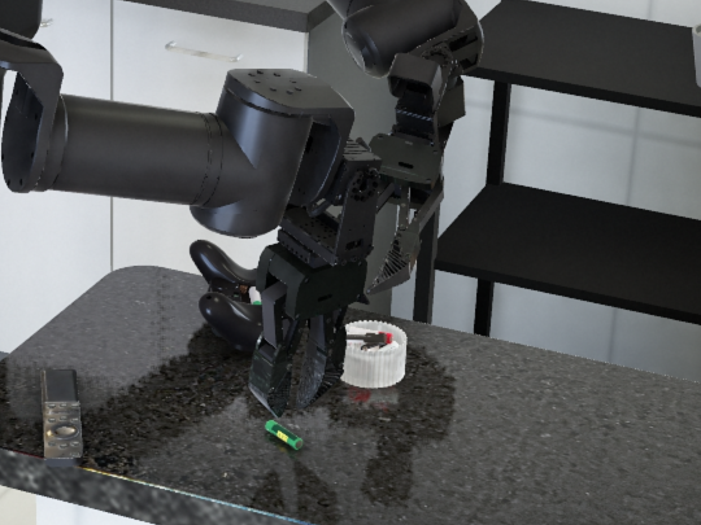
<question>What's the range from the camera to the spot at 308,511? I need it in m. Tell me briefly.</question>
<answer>About 1.77 m.</answer>
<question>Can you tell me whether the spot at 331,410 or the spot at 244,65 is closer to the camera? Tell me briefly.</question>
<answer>Looks like the spot at 331,410.</answer>
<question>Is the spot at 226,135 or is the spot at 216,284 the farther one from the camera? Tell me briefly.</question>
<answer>The spot at 216,284, I'd say.</answer>
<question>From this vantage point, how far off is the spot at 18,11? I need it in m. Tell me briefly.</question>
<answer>It's about 2.06 m away.</answer>
